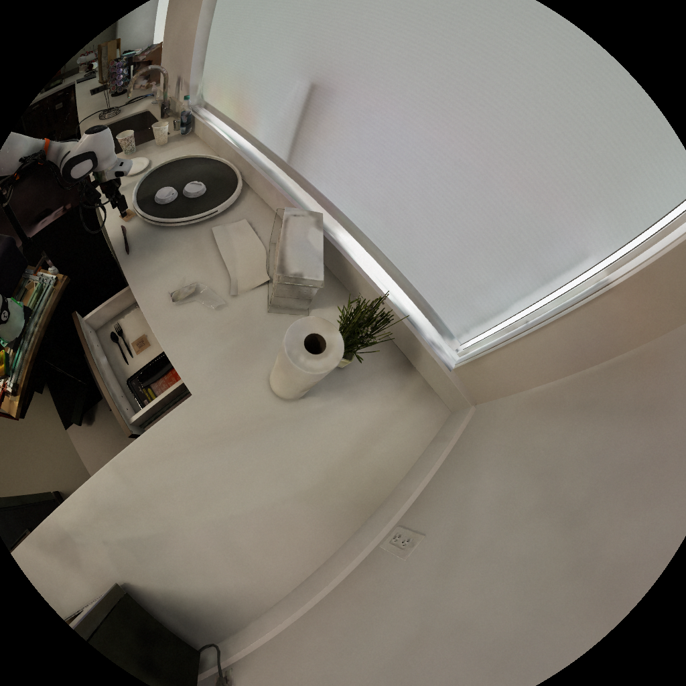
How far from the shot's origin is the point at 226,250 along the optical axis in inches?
31.02

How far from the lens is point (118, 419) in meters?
0.544

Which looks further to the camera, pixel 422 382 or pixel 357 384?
pixel 422 382

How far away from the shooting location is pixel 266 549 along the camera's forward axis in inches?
20.95

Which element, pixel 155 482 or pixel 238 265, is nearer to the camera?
pixel 155 482

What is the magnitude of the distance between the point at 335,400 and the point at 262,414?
0.207 metres

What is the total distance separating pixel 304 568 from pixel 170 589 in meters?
0.379

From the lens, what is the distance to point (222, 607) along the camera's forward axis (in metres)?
0.416

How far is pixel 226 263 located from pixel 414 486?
85.4cm

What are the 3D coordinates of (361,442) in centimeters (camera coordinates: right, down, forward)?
(5.2, 28.1, 73.2)

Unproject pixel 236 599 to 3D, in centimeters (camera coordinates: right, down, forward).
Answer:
(-27.9, 67.0, 44.0)

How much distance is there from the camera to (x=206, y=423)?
1.987ft

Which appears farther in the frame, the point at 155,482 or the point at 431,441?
the point at 431,441

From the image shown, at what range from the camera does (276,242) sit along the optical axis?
864mm

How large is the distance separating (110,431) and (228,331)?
1.204m

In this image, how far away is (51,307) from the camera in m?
0.611

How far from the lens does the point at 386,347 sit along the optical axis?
0.877m
